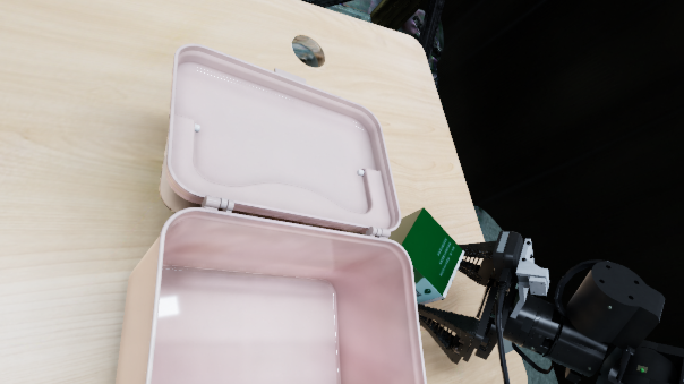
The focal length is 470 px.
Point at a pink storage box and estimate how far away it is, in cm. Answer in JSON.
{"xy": [284, 299], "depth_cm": 47.1}
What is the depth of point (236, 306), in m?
0.44
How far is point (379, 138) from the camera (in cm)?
50.3
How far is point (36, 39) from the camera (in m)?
0.42
